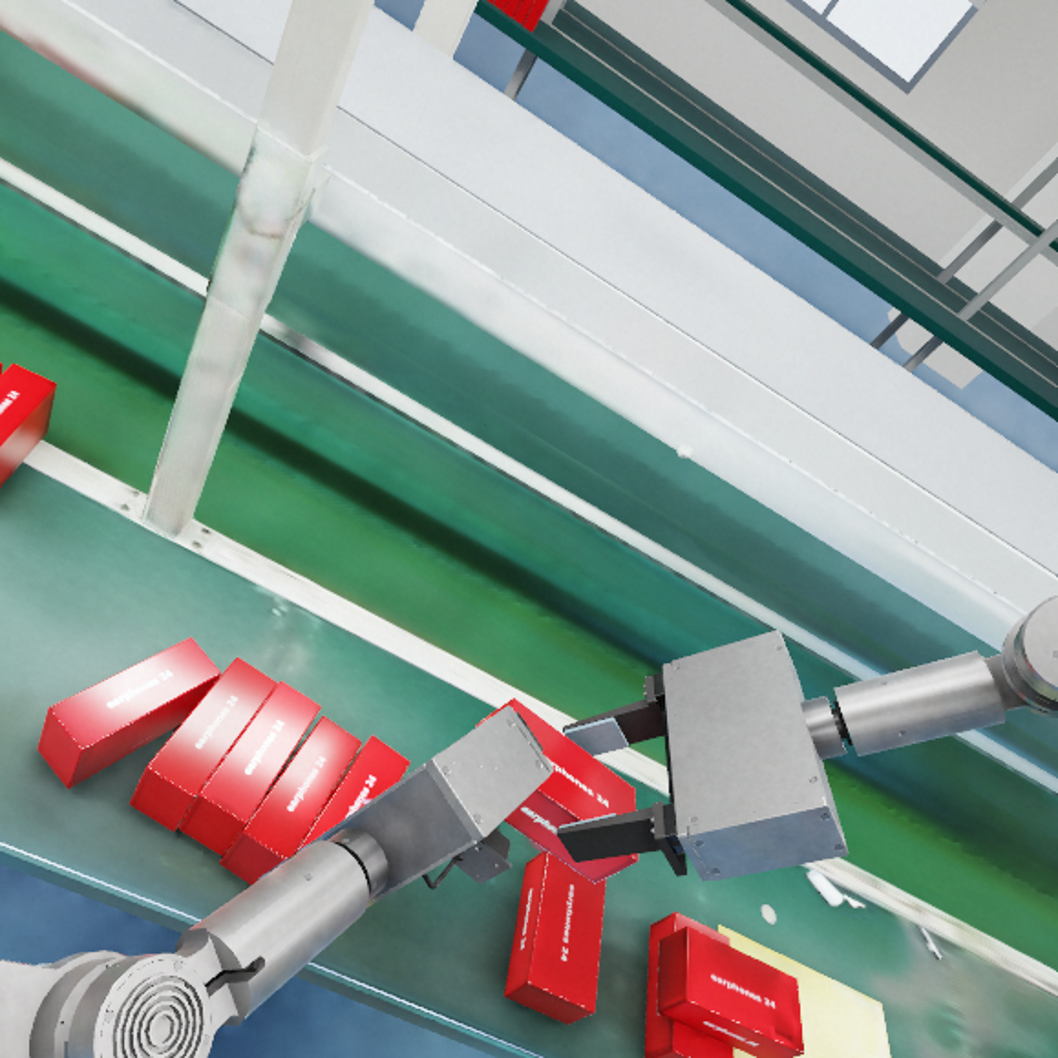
Q: What's the grasp width for the red box at column 713, row 994, in centimetres?
A: Just about 7.4 cm.
Q: The red box at column 713, row 994 — real length, in centimetres?
A: Roughly 13.1 cm.
Q: Any idea how far the red box at column 713, row 994 is from the grey metal post at column 267, row 211, in centimetres?
A: Estimated: 69.5 cm.
Q: Range to the grey metal post at column 267, row 211, in centimetres?
A: It's roughly 56.9 cm from the lens.
